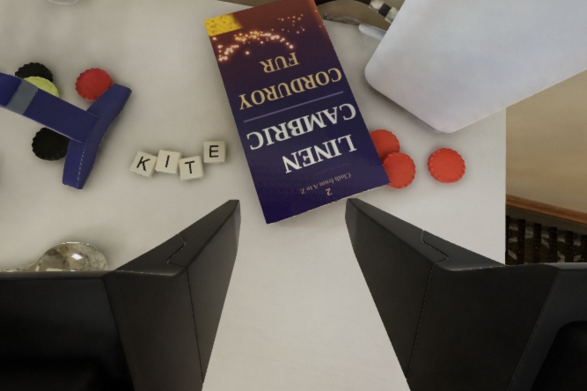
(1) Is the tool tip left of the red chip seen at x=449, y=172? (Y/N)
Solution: Y
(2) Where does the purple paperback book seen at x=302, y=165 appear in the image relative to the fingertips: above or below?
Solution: The purple paperback book seen at x=302, y=165 appears above the fingertips in the image.
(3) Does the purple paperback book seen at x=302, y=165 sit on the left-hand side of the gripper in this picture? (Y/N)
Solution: N
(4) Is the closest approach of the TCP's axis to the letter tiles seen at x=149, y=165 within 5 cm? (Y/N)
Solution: N
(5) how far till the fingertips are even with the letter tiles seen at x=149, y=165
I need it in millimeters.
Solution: 123 mm ahead.
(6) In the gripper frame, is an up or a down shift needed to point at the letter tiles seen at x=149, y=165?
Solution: Go down.
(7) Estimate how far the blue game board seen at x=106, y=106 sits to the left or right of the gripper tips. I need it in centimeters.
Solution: Best guess: 15.4 cm to the left.
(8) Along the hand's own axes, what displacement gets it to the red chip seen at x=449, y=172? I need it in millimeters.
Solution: Go 150 mm to the right, 31 mm down and 120 mm forward.
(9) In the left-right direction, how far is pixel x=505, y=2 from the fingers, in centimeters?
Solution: 10.4 cm to the right or so.
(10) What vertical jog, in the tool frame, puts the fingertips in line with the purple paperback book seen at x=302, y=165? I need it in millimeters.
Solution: Move the gripper 17 mm down.
